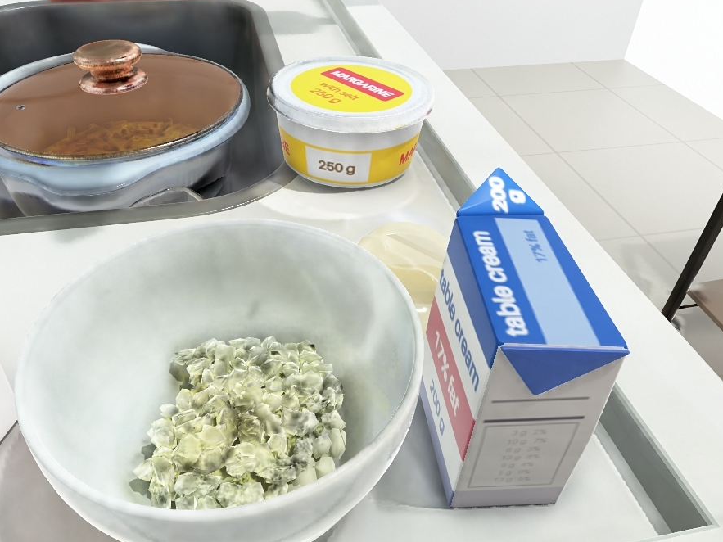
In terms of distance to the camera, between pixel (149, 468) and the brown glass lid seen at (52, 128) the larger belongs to the brown glass lid seen at (52, 128).
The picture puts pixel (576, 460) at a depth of 0.198m.
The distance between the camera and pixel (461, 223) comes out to 0.197m.
